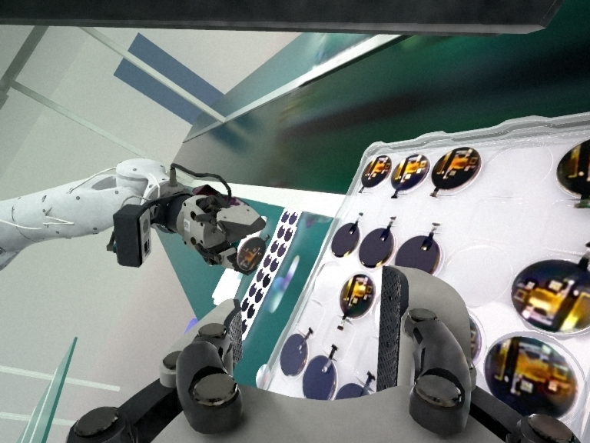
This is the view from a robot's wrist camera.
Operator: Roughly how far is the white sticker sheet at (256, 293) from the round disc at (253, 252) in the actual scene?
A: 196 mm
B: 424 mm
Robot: B: 424 mm
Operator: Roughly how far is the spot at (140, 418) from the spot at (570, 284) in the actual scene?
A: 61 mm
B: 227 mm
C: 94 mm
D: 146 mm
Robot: B: 227 mm
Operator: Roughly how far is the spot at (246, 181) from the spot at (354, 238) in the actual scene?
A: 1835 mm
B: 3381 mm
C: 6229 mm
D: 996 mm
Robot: D: 996 mm
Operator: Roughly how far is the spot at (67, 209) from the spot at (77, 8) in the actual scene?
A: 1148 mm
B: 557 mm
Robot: B: 557 mm
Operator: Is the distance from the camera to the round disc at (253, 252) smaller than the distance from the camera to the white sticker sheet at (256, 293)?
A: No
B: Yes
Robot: B: Yes
